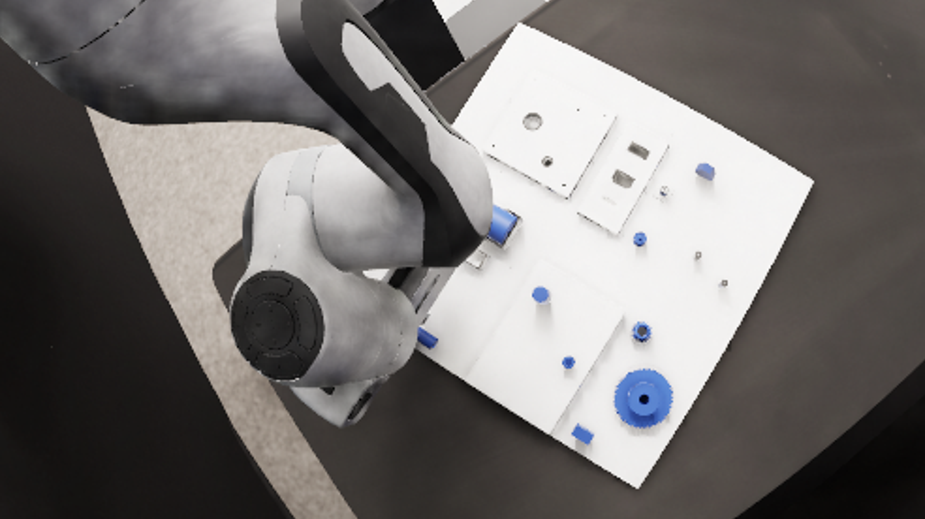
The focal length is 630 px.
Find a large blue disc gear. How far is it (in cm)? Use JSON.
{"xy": [632, 407], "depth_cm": 62.0}
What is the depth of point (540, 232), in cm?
67.9
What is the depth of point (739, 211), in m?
0.639
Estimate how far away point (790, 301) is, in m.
0.624
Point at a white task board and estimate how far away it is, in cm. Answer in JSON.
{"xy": [604, 136], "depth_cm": 66.8}
